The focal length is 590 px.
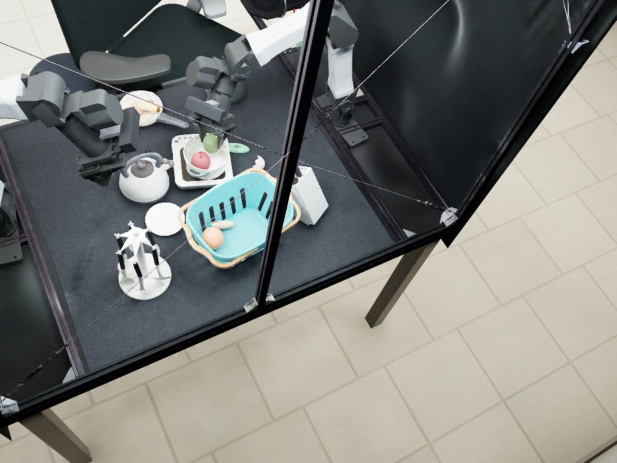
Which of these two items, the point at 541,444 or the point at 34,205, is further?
the point at 541,444

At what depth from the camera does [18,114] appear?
1.038m

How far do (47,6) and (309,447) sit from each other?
237.4 cm

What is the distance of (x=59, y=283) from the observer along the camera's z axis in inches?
54.74

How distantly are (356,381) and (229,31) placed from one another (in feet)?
4.512

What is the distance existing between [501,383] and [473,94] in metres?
1.278

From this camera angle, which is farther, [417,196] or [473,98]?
[417,196]

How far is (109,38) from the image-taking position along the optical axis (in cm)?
202.0

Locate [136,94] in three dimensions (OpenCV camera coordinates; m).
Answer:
(-0.489, -0.390, 1.676)

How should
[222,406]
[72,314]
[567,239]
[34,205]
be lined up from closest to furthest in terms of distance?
[72,314] < [34,205] < [222,406] < [567,239]

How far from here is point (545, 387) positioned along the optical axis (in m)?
2.256

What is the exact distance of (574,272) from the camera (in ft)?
8.332

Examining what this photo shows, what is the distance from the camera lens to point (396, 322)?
2.299m

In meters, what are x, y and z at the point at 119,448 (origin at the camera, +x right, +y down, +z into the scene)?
(-0.619, 0.710, 1.932)

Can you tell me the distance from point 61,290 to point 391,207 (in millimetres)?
872

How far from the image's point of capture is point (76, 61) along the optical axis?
1941mm

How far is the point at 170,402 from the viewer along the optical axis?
2.027m

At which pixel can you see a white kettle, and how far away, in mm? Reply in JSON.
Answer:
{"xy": [157, 181], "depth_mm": 1504}
